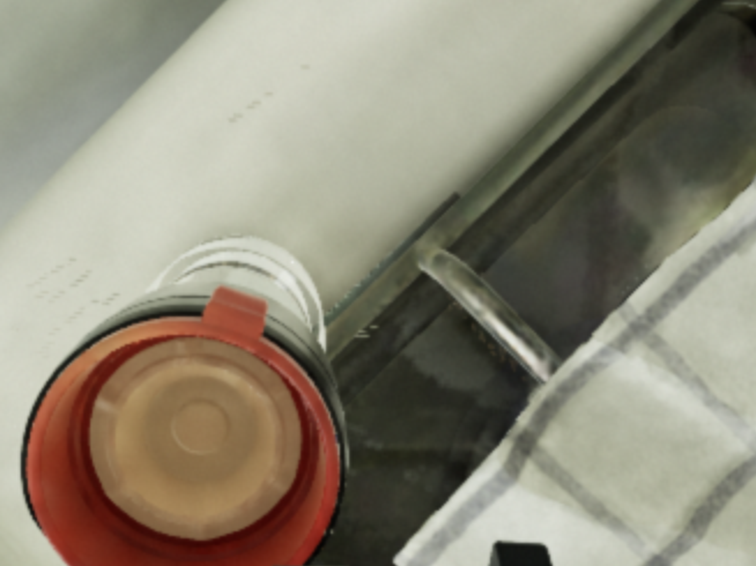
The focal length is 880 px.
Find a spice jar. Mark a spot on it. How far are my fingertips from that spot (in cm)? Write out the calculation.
Where the fingertips would meet: at (238, 539), depth ≈ 13.2 cm
Spice jar: at (209, 389), depth ≈ 12.7 cm
Forward = object depth - fingertip depth = 12.7 - 13.2 = -0.5 cm
Right of the fingertips ≈ -0.4 cm
Down from the fingertips ≈ -2.3 cm
Total distance = sqrt(forward^2 + right^2 + down^2) = sqrt((-0.5)^2 + (-0.4)^2 + (-2.3)^2) = 2.4 cm
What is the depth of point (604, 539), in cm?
18.4
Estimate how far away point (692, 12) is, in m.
0.218
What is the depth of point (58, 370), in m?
0.105
